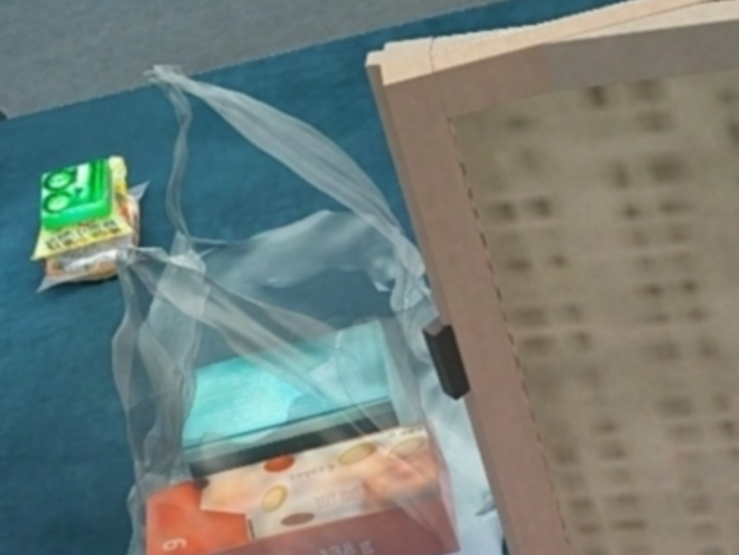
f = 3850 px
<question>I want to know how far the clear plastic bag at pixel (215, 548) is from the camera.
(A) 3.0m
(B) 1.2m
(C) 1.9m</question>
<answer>(A)</answer>
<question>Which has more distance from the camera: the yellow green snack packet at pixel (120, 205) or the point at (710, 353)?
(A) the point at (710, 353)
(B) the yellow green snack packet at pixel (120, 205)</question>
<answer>(B)</answer>
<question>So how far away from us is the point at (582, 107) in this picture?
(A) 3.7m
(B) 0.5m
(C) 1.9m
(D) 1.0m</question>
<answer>(C)</answer>
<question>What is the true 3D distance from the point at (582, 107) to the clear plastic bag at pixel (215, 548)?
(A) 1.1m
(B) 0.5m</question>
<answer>(A)</answer>
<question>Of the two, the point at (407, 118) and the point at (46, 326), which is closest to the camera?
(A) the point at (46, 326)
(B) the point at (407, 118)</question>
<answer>(B)</answer>
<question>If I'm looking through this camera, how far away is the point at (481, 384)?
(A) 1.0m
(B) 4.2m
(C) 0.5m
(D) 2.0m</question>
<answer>(D)</answer>
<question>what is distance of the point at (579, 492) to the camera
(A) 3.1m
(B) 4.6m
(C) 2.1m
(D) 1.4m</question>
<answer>(C)</answer>
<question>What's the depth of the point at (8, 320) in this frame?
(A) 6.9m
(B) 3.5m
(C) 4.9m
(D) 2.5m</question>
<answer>(B)</answer>
